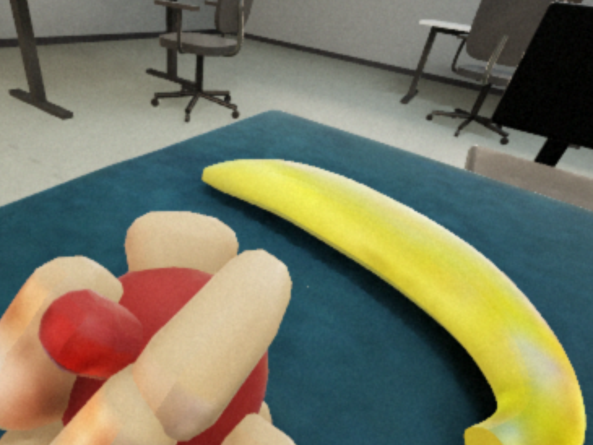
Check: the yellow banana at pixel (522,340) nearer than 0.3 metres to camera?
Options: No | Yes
Yes
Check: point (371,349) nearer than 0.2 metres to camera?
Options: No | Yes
Yes
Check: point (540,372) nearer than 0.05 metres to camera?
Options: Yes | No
No
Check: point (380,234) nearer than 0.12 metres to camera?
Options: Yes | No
No
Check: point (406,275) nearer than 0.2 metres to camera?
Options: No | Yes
Yes
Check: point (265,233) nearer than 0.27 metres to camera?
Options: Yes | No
Yes
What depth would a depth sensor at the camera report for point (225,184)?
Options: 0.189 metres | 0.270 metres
0.189 metres
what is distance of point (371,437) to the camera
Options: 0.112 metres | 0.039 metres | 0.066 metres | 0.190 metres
0.112 metres
